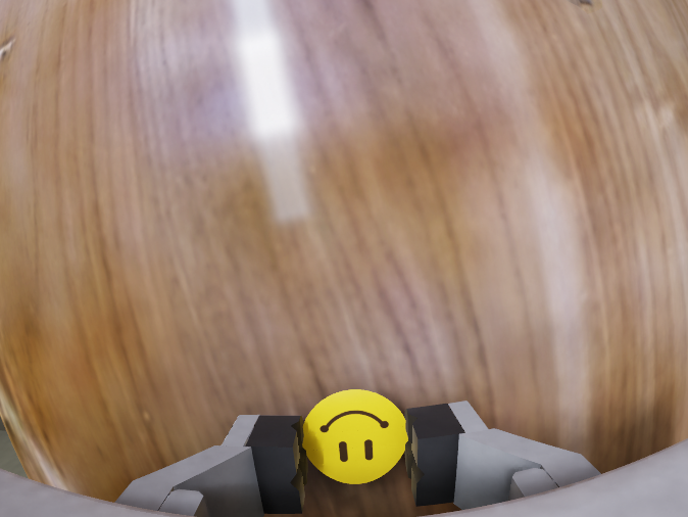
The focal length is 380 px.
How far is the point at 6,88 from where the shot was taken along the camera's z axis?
0.098 metres

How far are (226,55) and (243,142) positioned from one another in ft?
0.093

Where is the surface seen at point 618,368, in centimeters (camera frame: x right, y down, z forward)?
(9.1, 3.6, 10.1)

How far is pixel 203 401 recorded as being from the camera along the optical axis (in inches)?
4.07

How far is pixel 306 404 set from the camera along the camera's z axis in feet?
0.338

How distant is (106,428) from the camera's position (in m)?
0.105

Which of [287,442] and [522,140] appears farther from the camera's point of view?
[522,140]

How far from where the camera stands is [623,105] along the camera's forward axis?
0.096 metres

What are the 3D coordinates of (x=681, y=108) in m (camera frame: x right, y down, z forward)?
(0.125, -0.055, 0.095)

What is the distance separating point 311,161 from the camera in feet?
0.324

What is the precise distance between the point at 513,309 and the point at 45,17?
0.197 meters

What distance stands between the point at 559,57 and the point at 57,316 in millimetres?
183

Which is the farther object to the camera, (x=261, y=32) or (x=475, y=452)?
(x=261, y=32)

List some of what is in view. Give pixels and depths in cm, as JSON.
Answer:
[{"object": "yellow smiley-face sticker", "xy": [369, 452], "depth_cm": 8.4}]

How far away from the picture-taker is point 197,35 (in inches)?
3.81

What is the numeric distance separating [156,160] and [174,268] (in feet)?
0.104

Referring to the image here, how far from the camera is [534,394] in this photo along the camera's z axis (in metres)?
0.102
